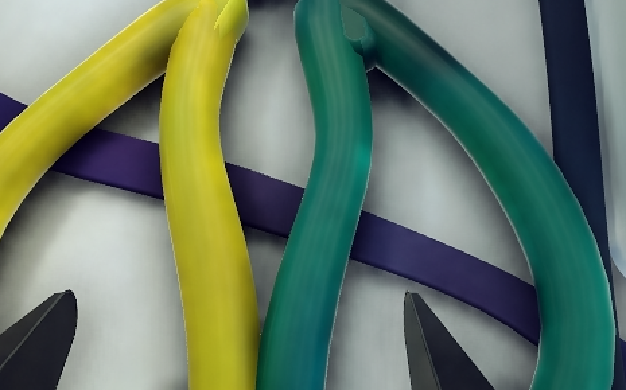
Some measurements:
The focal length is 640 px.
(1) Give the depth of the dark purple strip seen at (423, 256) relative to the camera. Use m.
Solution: 0.10 meters
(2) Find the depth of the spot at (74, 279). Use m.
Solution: 0.11 meters
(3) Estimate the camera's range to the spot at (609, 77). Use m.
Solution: 0.11 meters
